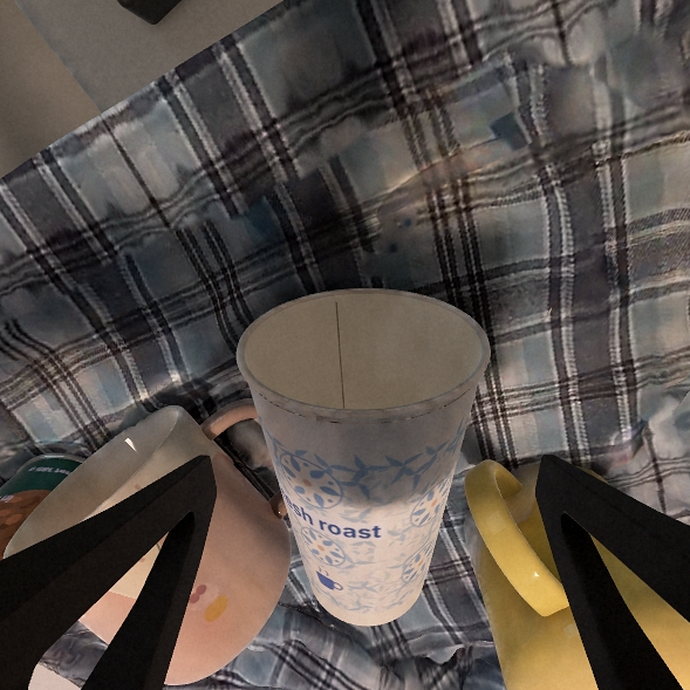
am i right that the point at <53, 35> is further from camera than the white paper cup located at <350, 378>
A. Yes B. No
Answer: A
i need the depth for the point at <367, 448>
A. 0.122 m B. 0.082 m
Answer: A
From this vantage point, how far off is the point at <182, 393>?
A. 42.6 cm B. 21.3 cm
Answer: B
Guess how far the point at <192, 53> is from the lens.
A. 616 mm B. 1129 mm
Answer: A
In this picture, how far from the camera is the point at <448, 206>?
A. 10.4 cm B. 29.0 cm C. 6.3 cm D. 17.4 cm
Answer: D
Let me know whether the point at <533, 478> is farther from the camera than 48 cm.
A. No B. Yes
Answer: A
